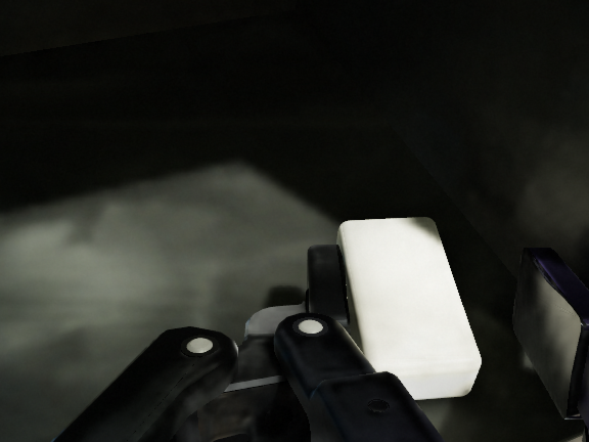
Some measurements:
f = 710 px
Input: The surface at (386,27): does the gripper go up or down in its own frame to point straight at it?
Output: up
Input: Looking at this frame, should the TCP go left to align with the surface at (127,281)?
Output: yes
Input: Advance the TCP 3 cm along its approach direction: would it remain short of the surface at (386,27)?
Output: yes
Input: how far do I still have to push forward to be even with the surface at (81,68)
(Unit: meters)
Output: approximately 0.105 m
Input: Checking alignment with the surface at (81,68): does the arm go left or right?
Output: left
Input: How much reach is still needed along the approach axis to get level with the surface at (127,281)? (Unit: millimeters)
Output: approximately 14 mm
